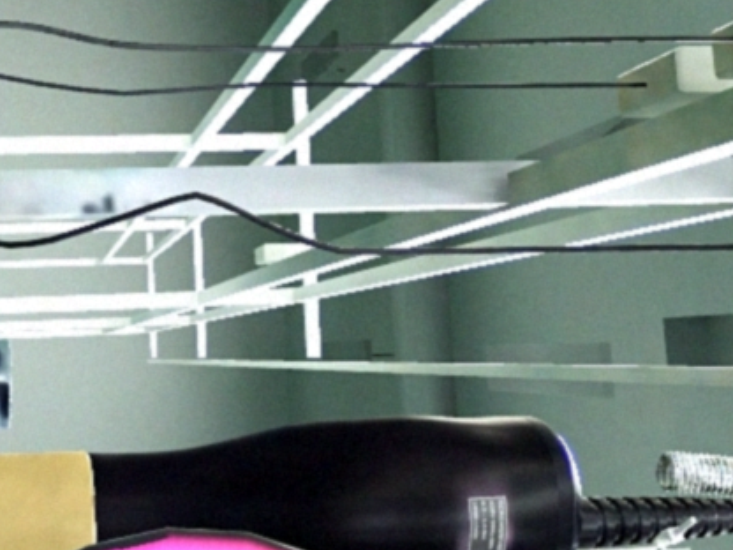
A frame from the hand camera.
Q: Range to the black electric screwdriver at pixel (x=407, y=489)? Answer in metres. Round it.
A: About 0.29 m.
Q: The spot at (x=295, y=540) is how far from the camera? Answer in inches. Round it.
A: About 11 in.
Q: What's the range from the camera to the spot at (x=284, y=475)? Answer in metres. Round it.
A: About 0.28 m.
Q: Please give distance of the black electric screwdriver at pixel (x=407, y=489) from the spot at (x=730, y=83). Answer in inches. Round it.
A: About 24 in.
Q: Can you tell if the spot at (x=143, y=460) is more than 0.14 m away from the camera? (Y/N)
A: Y.
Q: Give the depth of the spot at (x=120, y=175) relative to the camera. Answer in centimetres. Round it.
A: About 103 cm.
